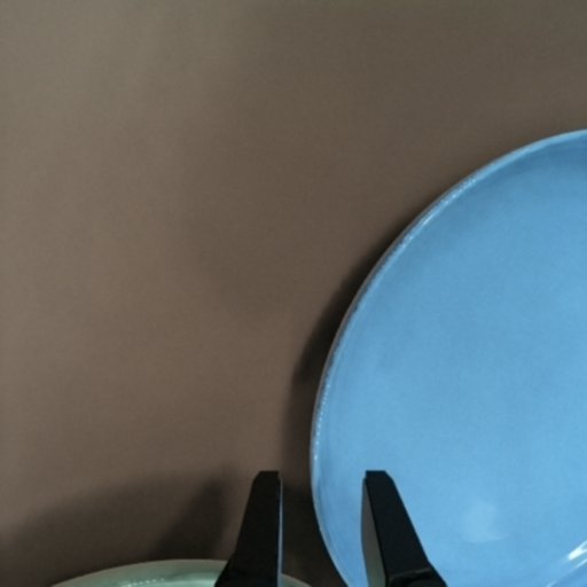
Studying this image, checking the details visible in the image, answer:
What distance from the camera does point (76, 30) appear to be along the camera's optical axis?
0.139 m

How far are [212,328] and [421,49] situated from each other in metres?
0.110

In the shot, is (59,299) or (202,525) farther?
(202,525)

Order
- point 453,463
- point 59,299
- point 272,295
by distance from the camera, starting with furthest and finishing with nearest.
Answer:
point 453,463
point 272,295
point 59,299

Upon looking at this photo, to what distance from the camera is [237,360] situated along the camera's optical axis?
178 millimetres

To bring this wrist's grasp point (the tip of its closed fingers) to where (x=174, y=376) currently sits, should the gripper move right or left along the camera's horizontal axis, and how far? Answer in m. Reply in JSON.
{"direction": "left", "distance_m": 0.046}

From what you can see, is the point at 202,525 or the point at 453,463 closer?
the point at 202,525

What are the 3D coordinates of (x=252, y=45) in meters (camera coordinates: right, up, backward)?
(-0.012, 0.071, -0.154)

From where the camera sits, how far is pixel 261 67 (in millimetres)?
156

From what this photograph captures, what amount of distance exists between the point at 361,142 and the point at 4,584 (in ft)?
0.598

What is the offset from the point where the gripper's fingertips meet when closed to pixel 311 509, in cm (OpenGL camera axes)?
(-0.1, -2.3, -5.5)

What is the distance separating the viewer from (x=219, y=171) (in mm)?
160

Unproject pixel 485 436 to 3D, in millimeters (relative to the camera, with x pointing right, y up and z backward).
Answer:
(77, -57, -216)

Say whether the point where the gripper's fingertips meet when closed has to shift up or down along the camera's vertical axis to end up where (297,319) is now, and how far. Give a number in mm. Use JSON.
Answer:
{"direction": "up", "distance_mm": 50}

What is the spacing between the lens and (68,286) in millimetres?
155

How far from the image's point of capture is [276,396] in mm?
187

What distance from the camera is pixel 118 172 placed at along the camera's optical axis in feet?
0.497

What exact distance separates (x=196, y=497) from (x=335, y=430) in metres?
0.053

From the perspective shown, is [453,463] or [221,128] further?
[453,463]

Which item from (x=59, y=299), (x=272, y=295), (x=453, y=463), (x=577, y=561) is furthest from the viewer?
(x=577, y=561)

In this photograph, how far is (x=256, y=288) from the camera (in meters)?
0.174

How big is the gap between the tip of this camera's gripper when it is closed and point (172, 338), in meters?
0.067

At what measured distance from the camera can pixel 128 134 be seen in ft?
0.491

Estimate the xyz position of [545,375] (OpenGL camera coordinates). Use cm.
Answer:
(10.2, -3.3, -21.8)

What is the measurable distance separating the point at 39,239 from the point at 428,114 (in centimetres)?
12.5

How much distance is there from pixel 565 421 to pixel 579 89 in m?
0.133

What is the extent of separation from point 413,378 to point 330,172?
0.265 feet
